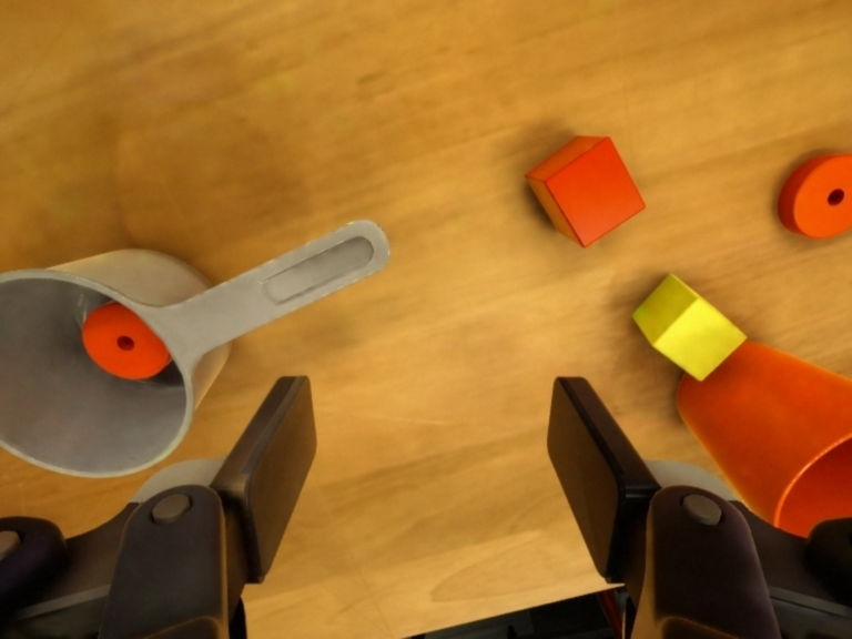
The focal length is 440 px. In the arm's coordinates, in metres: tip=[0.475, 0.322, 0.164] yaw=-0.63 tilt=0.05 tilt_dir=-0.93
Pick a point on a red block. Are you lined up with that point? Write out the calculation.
Red block: at (587, 201)
Where the gripper would land: (419, 276)
Gap right in the image ≈ 0.064 m
Gap up in the image ≈ 0.039 m
Image right, in the arm's axes = (cos(yaw), sin(yaw)) = (cos(-0.63), sin(-0.63)) = (0.808, -0.589)
Image up, in the arm's axes = (-sin(yaw), cos(yaw)) = (0.589, 0.808)
Move = gap right × image right + gap up × image up = 0.064 × (0.808, -0.589) + 0.039 × (0.589, 0.808) = (0.075, -0.006) m
Target = tip + move = (0.475, 0.322) + (0.075, -0.006) = (0.550, 0.316) m
Distance to move = √(0.075² + (-0.006)²) = 0.075 m
Lined up (within 0.02 m)? 0.075 ≥ 0.02, so no
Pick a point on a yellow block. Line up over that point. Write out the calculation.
Yellow block: at (680, 340)
Where the gripper would land: (419, 276)
Gap right in the image ≈ 0.117 m
Gap up in the image ≈ -0.023 m
Image right, in the arm's axes = (cos(yaw), sin(yaw)) = (cos(-0.63), sin(-0.63)) = (0.808, -0.589)
Image up, in the arm's axes = (-sin(yaw), cos(yaw)) = (0.589, 0.808)
Move = gap right × image right + gap up × image up = 0.117 × (0.808, -0.589) + (-0.023) × (0.589, 0.808) = (0.081, -0.087) m
Target = tip + move = (0.475, 0.322) + (0.081, -0.087) = (0.556, 0.235) m
Distance to move = √(0.081² + (-0.087)²) = 0.119 m
Lined up already (within 0.02 m)? 0.119 ≥ 0.02, so no
